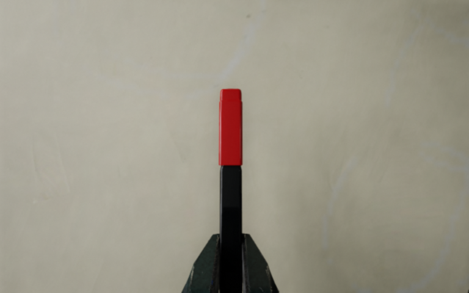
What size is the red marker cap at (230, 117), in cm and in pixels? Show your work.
Real span ~ 3.5 cm
Opposite edges: (230, 88), (230, 165)
Apparent span = 165 - 88 = 77 px
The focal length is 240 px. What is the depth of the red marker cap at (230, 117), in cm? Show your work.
Depth = focal length * real span / apparent span = 240 * 3.5 / 77 = 10.9 cm
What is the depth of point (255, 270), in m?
0.087
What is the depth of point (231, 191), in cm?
10.5
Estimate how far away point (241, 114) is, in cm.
10.9
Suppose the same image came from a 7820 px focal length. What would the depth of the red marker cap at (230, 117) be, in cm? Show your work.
Depth = focal length * real span / apparent span = 7820 * 3.5 / 77 = 355.5 cm
